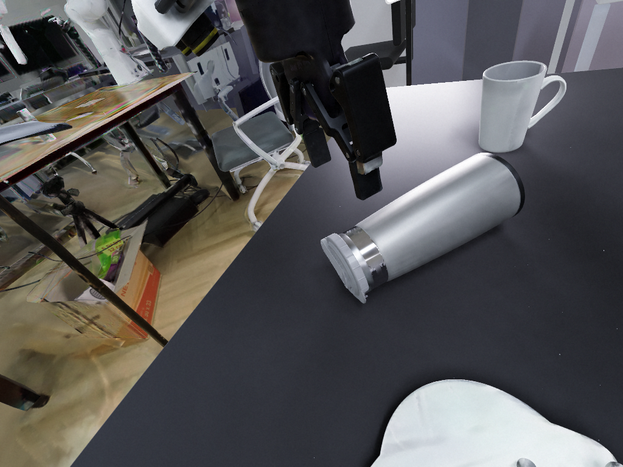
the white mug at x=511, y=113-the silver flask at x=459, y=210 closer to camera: silver flask
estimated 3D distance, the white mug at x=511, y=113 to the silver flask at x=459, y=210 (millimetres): 260
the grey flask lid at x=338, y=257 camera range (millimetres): 345
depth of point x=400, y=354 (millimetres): 323
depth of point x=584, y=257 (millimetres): 353
